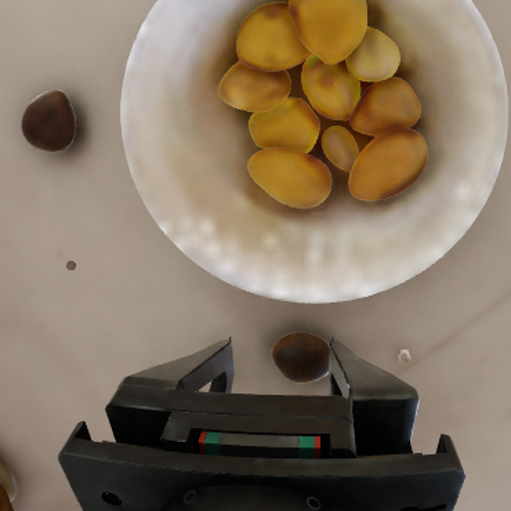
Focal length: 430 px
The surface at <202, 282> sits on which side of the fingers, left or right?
Confirmed: left.
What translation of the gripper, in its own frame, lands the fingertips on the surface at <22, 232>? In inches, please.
The surface at <22, 232> is 5.4 inches to the left, 2.0 inches up and 0.7 inches forward.
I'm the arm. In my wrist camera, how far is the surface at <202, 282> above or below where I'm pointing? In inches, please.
That's 1.0 inches up, gripper frame.
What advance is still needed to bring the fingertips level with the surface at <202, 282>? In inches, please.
0.7 inches from the fingertips.
